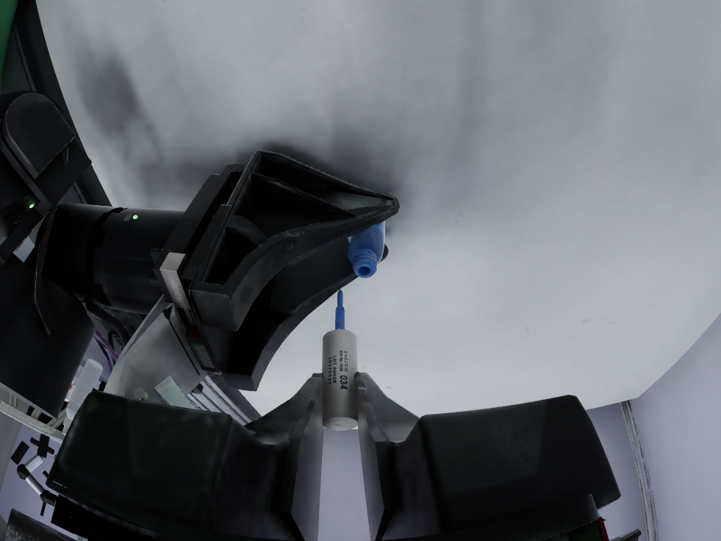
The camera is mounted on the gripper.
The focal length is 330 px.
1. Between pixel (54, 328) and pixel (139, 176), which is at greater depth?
pixel (139, 176)
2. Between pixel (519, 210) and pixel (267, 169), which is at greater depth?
pixel (519, 210)
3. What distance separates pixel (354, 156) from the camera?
approx. 18.5 cm
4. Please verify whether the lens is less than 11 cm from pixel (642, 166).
no
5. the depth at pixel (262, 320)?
approx. 16.6 cm
